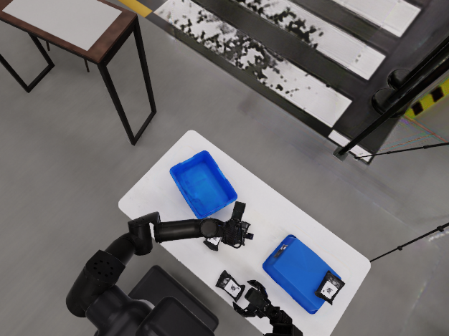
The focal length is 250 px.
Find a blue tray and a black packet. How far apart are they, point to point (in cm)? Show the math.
Blue tray: at (298, 270), depth ≈ 115.9 cm
Black packet: at (231, 284), depth ≈ 117.5 cm
Offset across the image ≈ 31.4 cm
Depth offset = 117.5 - 115.9 = 1.6 cm
Straight-line distance = √(offset across the image² + depth offset²) = √(31.4² + 1.6²) = 31.4 cm
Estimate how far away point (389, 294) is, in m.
1.933
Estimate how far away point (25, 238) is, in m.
2.000
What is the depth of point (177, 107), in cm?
238.7
